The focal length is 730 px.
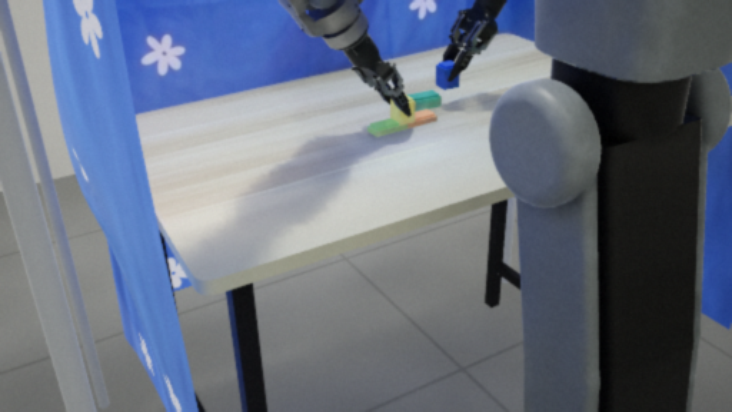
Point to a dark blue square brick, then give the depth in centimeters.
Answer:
(445, 70), 130.4 centimeters

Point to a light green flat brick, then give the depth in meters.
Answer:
(378, 128), 1.244 meters

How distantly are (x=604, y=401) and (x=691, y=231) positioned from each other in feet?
0.760

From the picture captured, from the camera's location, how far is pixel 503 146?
2.739ft

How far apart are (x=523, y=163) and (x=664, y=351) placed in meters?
0.315

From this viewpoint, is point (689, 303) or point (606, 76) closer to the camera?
point (606, 76)

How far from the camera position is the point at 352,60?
116.9 centimetres

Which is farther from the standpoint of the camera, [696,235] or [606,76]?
[696,235]

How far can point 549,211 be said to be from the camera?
845 millimetres

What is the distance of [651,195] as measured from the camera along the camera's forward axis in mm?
827

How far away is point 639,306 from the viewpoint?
864 millimetres

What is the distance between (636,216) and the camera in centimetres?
82.3

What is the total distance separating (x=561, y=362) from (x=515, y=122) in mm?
310

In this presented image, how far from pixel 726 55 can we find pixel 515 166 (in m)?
0.243

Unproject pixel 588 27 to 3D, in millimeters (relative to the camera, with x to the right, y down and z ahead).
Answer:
(225, -180, 740)

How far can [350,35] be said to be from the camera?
3.641 ft

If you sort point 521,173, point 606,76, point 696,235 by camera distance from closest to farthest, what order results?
point 606,76 → point 521,173 → point 696,235

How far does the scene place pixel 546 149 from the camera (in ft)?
2.536

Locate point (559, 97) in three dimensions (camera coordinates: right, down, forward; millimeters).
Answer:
(202, -113, 762)

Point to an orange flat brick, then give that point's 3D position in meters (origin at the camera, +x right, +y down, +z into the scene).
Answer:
[429, 115], at (0.113, -0.161, 1.292)
